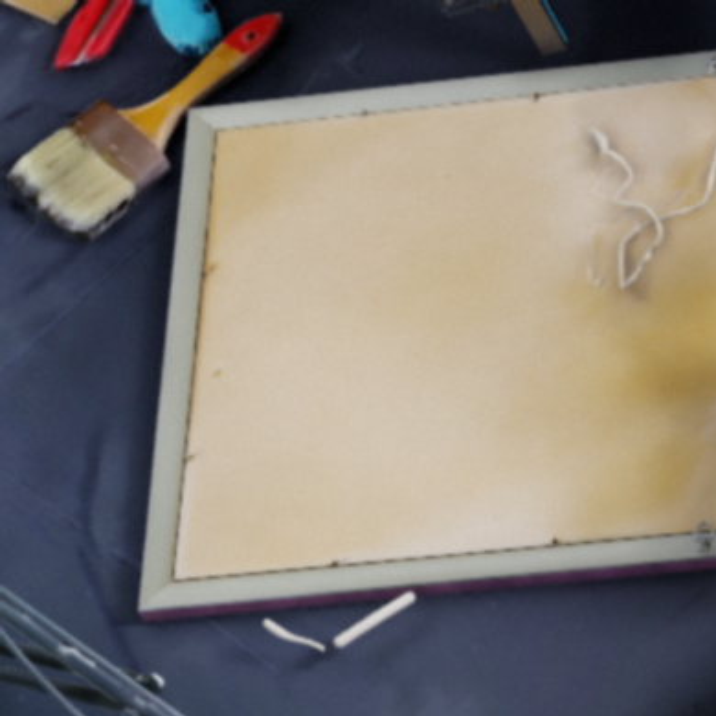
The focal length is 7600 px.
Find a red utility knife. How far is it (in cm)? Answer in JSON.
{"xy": [98, 21], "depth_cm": 492.0}
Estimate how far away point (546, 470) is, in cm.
464.2
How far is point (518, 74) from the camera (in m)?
4.823
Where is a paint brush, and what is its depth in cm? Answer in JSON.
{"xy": [116, 160], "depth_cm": 484.2}
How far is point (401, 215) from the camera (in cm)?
477.6
